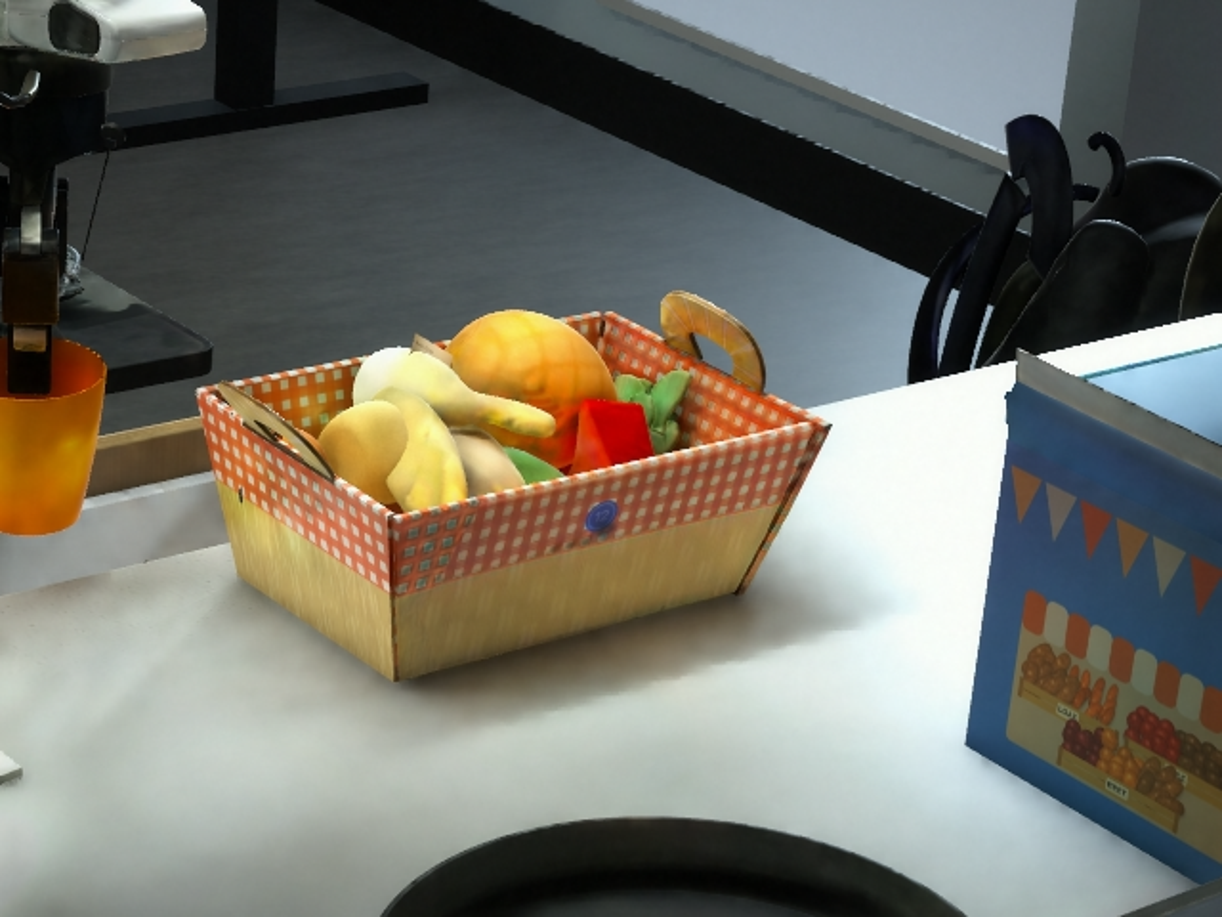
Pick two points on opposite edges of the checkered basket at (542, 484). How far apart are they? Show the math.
Actual size ≈ 30.8 cm
Endpoints: (231, 546), (832, 427)
Size in pixels = √((832 - 231)² + (546 - 427)²) = 613 px
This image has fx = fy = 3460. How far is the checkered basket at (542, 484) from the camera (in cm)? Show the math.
Depth = focal length · actual size / size in pixels = 3460 · 30.8 / 613 = 173.8 cm
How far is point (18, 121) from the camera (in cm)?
167.1
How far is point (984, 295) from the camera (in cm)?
260.0
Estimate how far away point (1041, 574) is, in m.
1.580
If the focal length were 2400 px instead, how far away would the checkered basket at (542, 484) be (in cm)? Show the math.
Depth = focal length · actual size / size in pixels = 2400 · 30.8 / 613 = 120.6 cm
